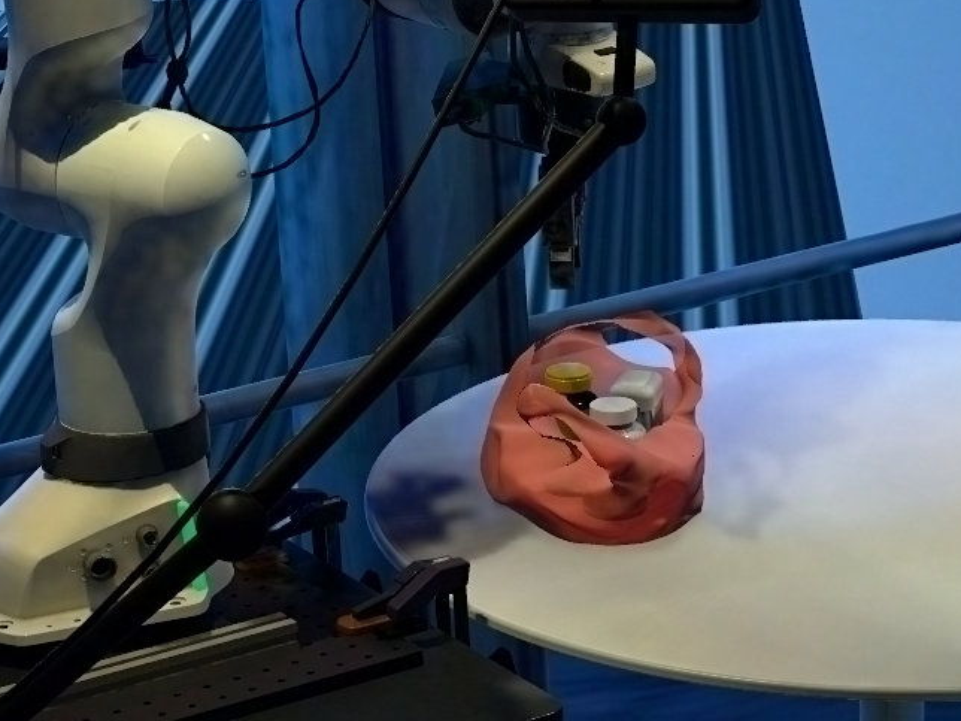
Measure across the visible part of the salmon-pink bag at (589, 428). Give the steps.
Real size ≈ 18.0 cm
Opposite edges: (486, 428), (697, 428)
Apparent size = 697 − 486 = 211 px
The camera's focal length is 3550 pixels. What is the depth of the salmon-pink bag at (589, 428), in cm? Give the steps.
Distance = focal length × real size / apparent size = 3550 × 18.0 / 211 = 302.8 cm
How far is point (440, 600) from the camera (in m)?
2.818
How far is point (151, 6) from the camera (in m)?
2.665
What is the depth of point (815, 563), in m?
2.889
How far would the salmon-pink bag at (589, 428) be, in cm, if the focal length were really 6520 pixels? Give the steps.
Distance = focal length × real size / apparent size = 6520 × 18.0 / 211 = 556.2 cm
